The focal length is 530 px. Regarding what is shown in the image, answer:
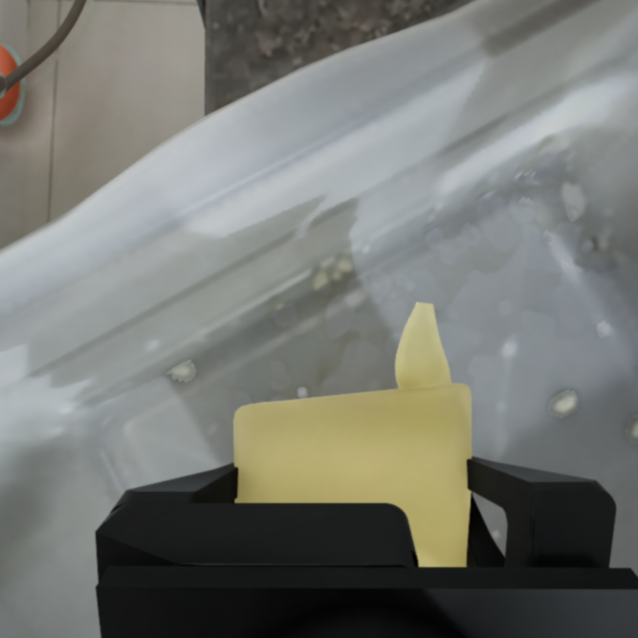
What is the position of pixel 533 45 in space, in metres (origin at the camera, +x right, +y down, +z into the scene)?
(0.059, -0.075, 0.143)

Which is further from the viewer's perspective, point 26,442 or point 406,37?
point 26,442

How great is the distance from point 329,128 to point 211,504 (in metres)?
0.095

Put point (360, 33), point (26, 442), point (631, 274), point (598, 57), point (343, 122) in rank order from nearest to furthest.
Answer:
point (343, 122)
point (598, 57)
point (26, 442)
point (631, 274)
point (360, 33)

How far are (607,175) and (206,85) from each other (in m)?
0.213

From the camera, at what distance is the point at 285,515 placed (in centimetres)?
12.3

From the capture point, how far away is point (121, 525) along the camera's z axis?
0.121 m

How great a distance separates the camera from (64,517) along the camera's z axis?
0.234 meters

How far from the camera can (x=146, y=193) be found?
0.129 metres

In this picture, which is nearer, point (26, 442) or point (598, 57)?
point (598, 57)

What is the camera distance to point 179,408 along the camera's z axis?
10.92 inches

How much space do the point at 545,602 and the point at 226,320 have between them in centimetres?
17.8

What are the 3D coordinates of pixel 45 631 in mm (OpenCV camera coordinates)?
(-99, 113, 196)

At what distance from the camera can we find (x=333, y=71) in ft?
0.431

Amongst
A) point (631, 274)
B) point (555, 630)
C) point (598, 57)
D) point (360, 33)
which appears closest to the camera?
point (555, 630)

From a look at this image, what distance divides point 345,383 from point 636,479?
16.3 centimetres

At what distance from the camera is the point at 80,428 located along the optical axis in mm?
263

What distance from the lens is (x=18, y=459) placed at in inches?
8.82

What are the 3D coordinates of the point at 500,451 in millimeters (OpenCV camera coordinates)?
(96, 70, 279)

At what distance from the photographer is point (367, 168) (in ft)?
0.560

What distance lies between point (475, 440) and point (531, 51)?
0.636 ft

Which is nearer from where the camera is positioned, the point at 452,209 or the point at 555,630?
the point at 555,630

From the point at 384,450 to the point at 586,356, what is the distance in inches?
6.47
